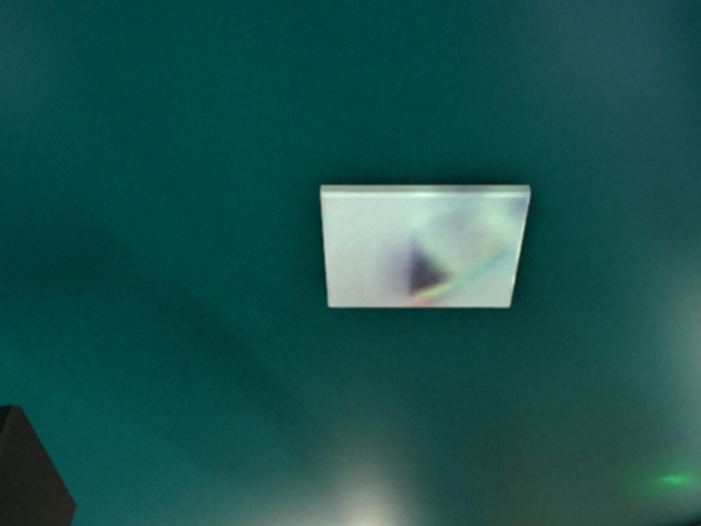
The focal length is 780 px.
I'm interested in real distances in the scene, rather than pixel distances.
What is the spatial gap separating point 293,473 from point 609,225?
0.105 m

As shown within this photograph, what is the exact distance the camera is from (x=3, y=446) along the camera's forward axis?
0.098m

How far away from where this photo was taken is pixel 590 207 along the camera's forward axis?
0.130 meters

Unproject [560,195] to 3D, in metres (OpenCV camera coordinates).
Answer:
(0.035, -0.011, 0.129)

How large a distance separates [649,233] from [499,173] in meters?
0.031

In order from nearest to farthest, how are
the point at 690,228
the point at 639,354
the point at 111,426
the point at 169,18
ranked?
1. the point at 169,18
2. the point at 690,228
3. the point at 639,354
4. the point at 111,426

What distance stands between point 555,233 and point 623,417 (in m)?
0.062

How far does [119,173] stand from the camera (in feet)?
0.420

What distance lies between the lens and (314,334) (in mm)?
156

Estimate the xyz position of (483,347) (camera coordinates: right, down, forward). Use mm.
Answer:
(27, 17, 158)

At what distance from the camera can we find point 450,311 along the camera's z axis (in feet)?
0.493

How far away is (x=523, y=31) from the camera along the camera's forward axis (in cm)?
10.8

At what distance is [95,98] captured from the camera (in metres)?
0.118

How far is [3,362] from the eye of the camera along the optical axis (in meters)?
0.166

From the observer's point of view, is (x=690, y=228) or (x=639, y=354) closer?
(x=690, y=228)

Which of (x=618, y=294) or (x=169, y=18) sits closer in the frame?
(x=169, y=18)

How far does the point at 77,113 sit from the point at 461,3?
60mm
